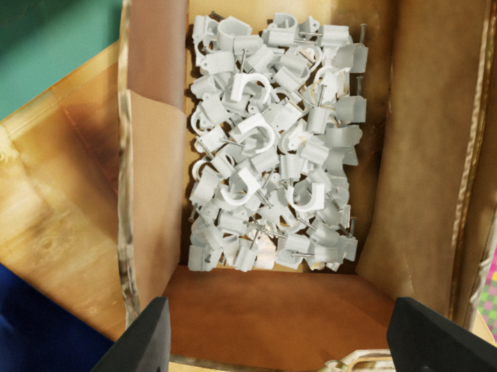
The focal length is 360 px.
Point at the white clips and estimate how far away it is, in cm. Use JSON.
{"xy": [280, 65], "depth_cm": 23.1}
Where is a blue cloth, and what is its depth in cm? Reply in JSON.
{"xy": [23, 329], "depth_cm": 26.9}
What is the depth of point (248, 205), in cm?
23.6
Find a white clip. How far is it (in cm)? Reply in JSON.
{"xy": [253, 122], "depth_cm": 21.8}
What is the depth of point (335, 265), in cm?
25.1
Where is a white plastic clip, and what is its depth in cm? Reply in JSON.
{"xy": [246, 177], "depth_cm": 22.2}
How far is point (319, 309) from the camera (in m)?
0.205
